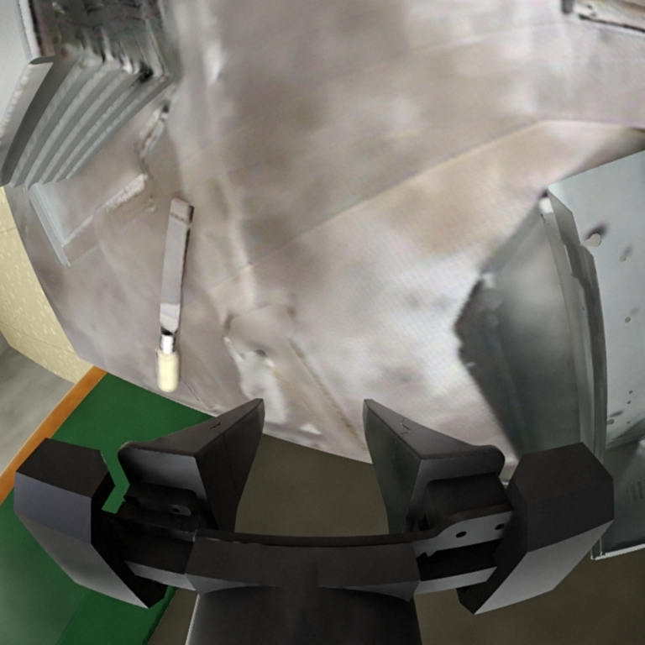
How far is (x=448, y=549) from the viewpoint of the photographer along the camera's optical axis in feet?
0.253

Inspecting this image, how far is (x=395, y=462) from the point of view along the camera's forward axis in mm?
104

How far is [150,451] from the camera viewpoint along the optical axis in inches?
3.29

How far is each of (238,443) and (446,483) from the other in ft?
0.248

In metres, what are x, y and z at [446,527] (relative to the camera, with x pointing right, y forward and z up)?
(0.031, 0.069, -0.052)

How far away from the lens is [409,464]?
3.63 inches

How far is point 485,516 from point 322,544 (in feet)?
0.138

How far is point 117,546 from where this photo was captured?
0.068 meters

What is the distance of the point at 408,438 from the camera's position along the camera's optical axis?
0.099 meters

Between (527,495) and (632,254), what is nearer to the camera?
(527,495)

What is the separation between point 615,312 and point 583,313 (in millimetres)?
76

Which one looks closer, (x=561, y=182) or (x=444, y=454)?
(x=444, y=454)

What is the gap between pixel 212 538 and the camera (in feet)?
0.231

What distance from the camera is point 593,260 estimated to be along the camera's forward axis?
9.9 cm

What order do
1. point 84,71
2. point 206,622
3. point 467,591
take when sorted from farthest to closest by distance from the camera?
point 84,71
point 467,591
point 206,622

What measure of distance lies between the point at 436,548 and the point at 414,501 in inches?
0.74

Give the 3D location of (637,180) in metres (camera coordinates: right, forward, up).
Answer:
(0.170, 0.110, 0.077)
